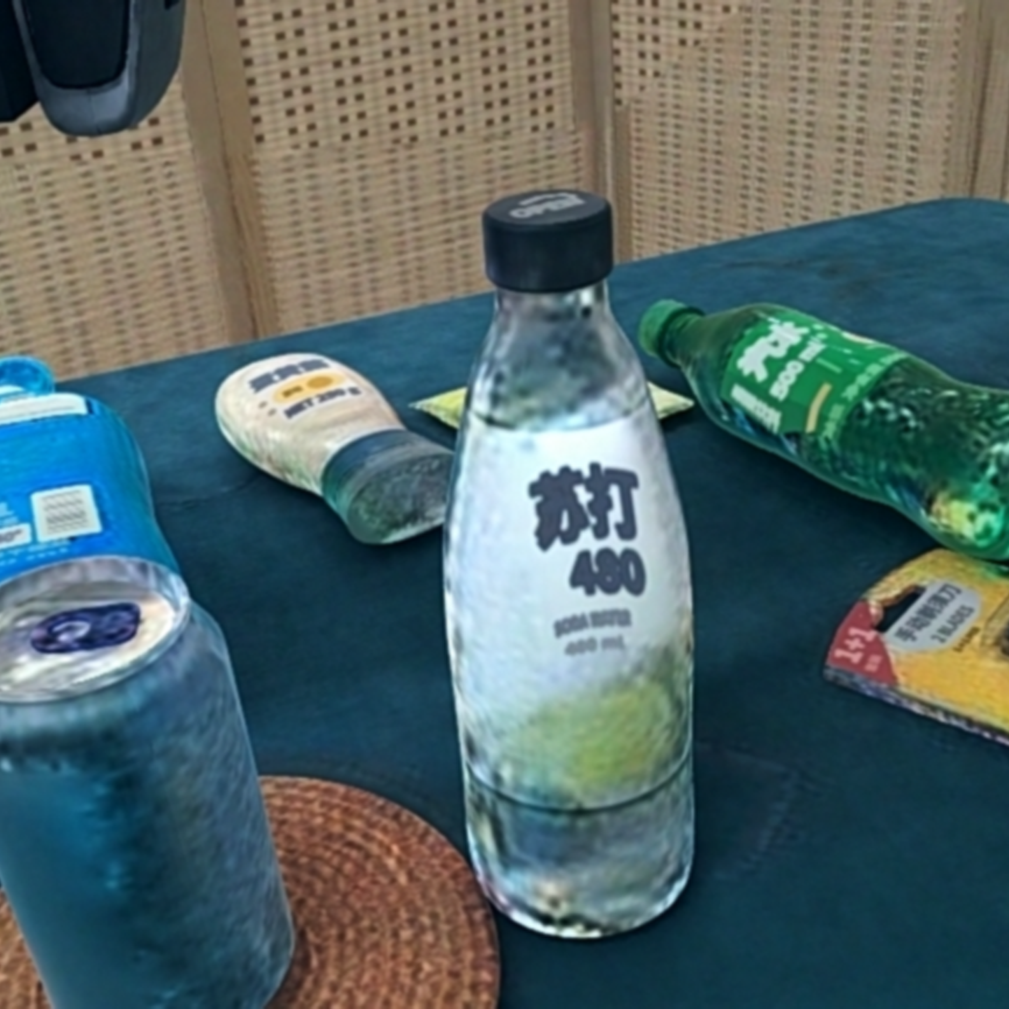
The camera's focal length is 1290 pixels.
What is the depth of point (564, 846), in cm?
34.5
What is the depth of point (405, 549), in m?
0.557
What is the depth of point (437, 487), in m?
0.554
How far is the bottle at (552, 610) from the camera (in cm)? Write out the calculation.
Actual size ≈ 6.3 cm
Opposite edges: (446, 617), (691, 602)
Apparent size = √((691 - 446)² + (617 - 602)²) = 245 px
Depth = focal length · actual size / apparent size = 1290 · 6.3 / 245 = 33.2 cm
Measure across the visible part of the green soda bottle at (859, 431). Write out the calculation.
Actual size ≈ 6.3 cm
Opposite edges: (839, 488), (890, 346)
Apparent size = √((890 - 839)² + (488 - 346)²) = 151 px
